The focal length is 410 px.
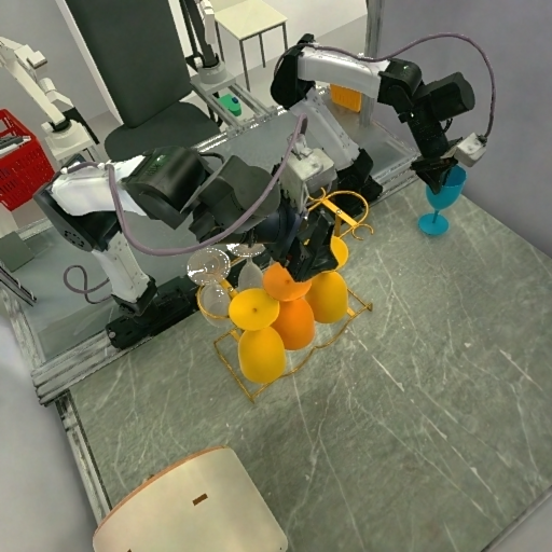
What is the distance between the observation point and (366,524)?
28.81 inches

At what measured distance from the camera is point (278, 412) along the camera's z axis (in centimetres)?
85.6

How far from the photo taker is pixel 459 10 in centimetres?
90.2

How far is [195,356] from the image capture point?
945 millimetres

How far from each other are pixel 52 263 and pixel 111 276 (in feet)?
1.56

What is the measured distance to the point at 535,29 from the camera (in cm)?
79.0

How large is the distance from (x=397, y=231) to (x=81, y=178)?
2.586 ft

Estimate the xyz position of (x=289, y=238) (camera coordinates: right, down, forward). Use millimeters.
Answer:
(17, -48, 533)

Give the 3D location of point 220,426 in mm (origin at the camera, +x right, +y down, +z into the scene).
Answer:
(-115, 311, 852)

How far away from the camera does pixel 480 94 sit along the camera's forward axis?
3.168ft

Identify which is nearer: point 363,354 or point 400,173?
point 363,354

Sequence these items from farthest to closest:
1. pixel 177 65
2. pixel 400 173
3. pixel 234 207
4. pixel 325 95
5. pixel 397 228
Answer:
pixel 177 65 → pixel 325 95 → pixel 400 173 → pixel 397 228 → pixel 234 207

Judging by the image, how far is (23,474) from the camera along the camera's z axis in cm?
70.8

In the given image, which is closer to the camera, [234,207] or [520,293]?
[234,207]

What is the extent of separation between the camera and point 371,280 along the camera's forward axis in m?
1.01

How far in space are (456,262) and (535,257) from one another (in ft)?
0.61

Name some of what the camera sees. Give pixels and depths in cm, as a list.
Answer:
- blue plastic wine glass [439, 201]: 95.4 cm
- yellow plastic wine glass [261, 342]: 65.0 cm
- gold wine glass rack [334, 208]: 70.7 cm

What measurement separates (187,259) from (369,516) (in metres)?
0.72
